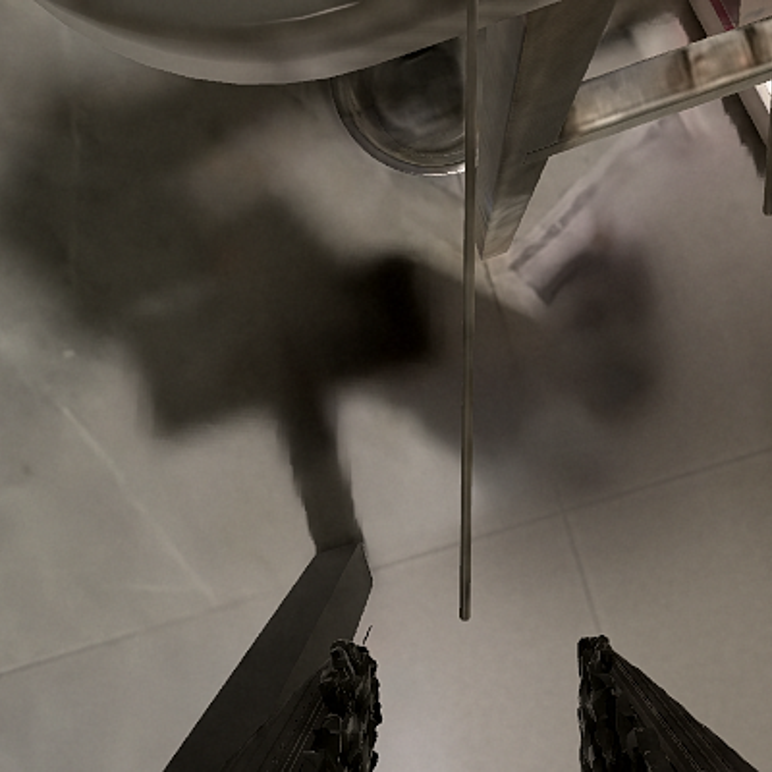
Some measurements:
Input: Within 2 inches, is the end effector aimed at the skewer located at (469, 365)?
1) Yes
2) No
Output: 1
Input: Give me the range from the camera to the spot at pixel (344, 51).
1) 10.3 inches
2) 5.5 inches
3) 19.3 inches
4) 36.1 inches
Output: 2
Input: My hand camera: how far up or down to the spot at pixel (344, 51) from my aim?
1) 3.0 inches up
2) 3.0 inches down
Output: 1
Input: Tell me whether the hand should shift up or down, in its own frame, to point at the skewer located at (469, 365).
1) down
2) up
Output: 2
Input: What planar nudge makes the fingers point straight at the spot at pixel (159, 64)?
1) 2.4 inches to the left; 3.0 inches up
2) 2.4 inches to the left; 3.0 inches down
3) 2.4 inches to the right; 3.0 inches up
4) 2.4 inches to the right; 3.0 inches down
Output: 1
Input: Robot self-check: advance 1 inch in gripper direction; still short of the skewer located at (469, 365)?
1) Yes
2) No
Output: 1
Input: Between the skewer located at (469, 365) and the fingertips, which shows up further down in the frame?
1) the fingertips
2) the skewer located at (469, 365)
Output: 1
